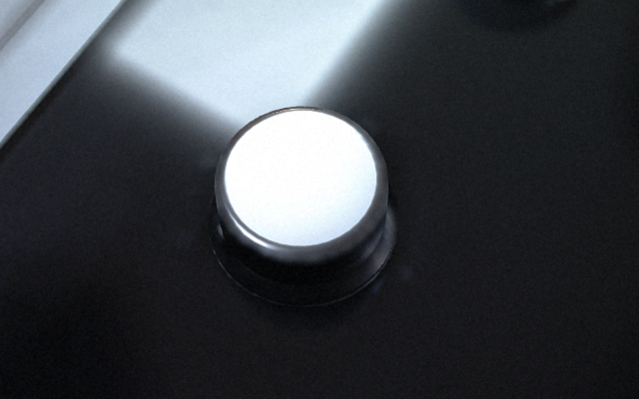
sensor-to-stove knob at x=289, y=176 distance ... 34.5 cm
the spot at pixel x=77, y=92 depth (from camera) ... 38.3 cm
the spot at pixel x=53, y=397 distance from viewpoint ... 34.5 cm
